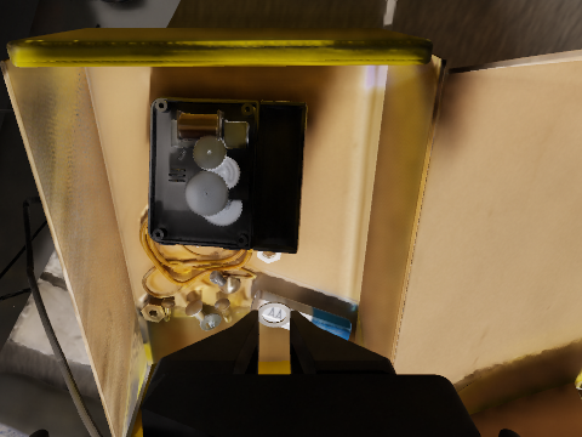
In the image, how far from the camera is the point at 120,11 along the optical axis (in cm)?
65.3

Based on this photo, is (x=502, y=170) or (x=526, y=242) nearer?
(x=502, y=170)

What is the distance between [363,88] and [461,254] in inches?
2.89

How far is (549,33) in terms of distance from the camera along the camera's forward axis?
0.575 ft

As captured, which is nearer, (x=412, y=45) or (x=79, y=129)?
(x=412, y=45)

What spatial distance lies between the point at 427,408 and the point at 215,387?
0.046m

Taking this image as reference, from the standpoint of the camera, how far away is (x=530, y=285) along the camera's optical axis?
190mm

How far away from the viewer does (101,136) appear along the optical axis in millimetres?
182

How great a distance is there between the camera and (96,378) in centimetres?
17.7

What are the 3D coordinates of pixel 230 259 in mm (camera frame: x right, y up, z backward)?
(-29, -19, -212)

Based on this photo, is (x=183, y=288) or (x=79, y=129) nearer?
(x=79, y=129)

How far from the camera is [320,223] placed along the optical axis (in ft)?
0.682

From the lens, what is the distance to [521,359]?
21.4 centimetres

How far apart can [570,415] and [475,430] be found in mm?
178

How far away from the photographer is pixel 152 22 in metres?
0.662

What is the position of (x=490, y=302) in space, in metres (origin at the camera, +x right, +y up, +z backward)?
(0.081, -0.034, -0.186)

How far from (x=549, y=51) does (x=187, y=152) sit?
14.6 cm
